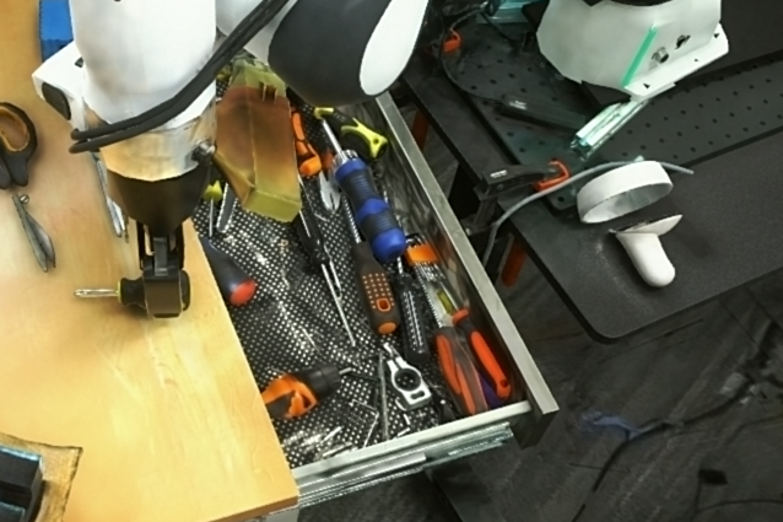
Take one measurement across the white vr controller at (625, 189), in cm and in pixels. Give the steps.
Actual size ≈ 9.1 cm
Opposite edges: (578, 206), (667, 175)
Size in pixels = sqrt((667 - 578)^2 + (206 - 175)^2) = 94 px
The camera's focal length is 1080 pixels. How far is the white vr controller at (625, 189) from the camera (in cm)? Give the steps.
Distance = focal length * actual size / size in pixels = 1080 * 9.1 / 94 = 104.6 cm
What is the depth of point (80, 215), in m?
0.956
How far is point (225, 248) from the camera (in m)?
1.100
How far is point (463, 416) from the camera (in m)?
1.027
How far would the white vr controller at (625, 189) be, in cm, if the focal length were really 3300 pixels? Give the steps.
Distance = focal length * actual size / size in pixels = 3300 * 9.1 / 94 = 319.5 cm
